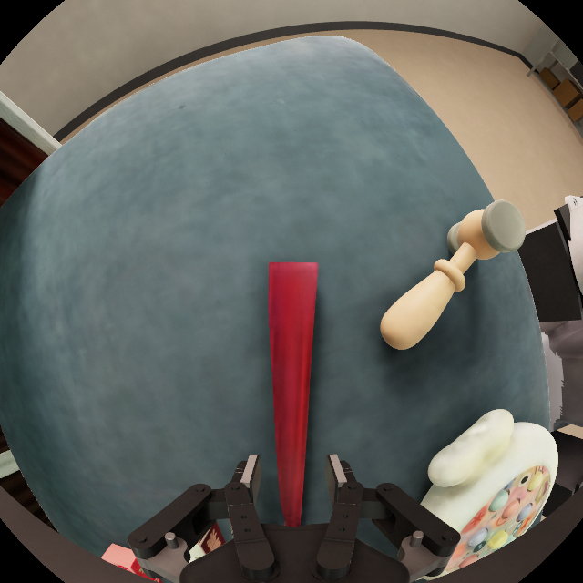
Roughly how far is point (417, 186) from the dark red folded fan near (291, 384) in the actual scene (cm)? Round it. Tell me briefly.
About 19 centimetres.
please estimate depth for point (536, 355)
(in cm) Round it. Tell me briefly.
Close to 17 centimetres.
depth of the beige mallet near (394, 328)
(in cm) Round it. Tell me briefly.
It's 15 centimetres away.
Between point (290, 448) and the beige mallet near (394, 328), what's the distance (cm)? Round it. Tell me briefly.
~11 centimetres
